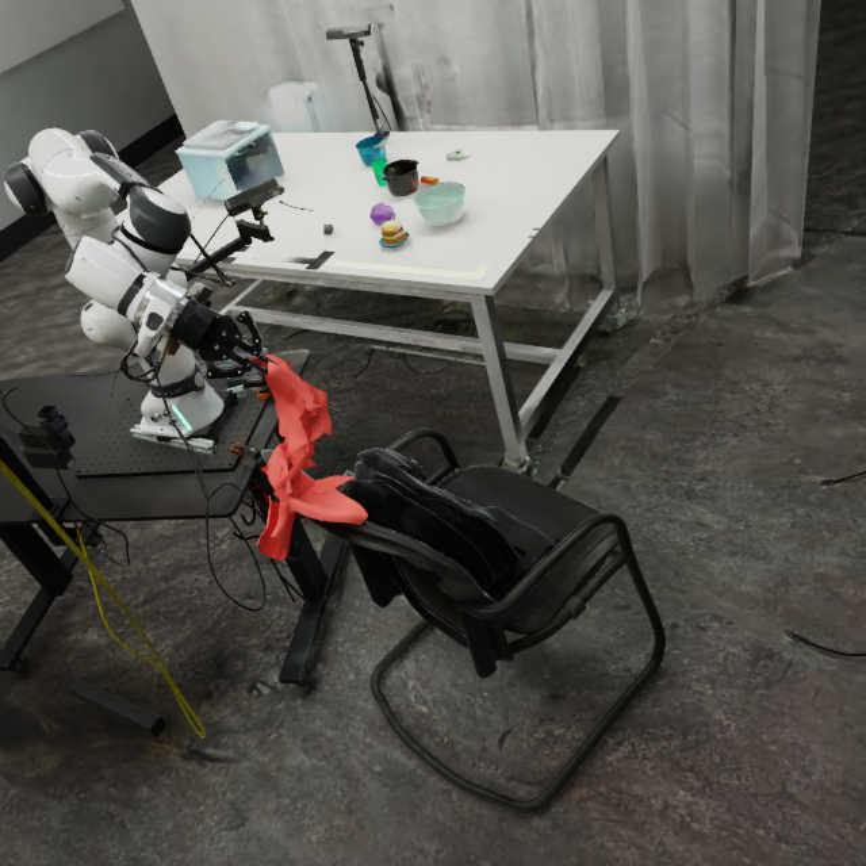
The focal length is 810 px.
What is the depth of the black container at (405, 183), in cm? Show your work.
Actual size ≈ 12.4 cm
Edges: (381, 177), (419, 177)
Size in pixels = 419 - 381 = 38 px
Distance from the camera = focal length * actual size / size in pixels = 810 * 12.4 / 38 = 264.3 cm
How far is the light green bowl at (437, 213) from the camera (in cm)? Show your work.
Actual size ≈ 14.0 cm
Edges: (419, 211), (464, 196)
Size in pixels = sqrt((464 - 419)^2 + (211 - 196)^2) = 47 px
Distance from the camera = focal length * actual size / size in pixels = 810 * 14.0 / 47 = 241.3 cm
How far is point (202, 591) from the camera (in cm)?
268.0
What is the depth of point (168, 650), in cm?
252.8
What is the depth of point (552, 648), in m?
2.21
